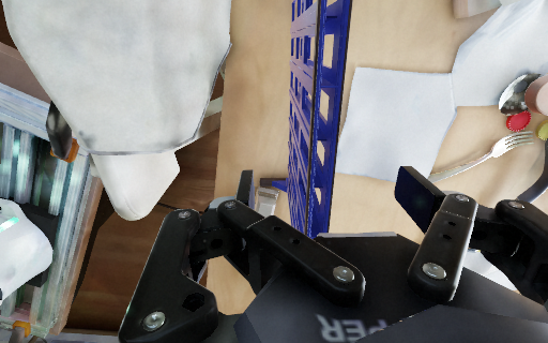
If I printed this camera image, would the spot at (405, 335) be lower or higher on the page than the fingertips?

lower

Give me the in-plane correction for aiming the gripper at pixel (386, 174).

right 153 millimetres, down 113 millimetres

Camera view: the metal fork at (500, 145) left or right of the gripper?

right

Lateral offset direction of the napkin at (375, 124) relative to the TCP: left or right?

right

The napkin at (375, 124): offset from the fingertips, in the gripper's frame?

right 125 millimetres, down 35 millimetres, forward 239 millimetres

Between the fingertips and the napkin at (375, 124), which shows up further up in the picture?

the napkin at (375, 124)

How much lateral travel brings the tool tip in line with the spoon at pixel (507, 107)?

right 312 millimetres

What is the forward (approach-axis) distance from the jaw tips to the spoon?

232 millimetres

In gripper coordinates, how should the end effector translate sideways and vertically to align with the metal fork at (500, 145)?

right 329 millimetres, down 69 millimetres

